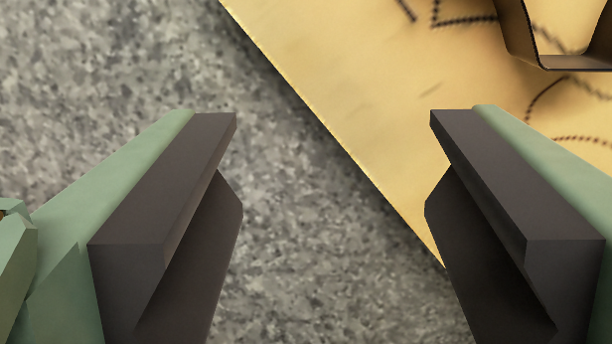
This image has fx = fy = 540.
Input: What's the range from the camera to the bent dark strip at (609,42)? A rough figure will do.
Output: ~13 centimeters.
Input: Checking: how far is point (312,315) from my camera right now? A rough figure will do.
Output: ~20 centimeters.
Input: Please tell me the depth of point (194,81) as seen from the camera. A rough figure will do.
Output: ~17 centimeters.
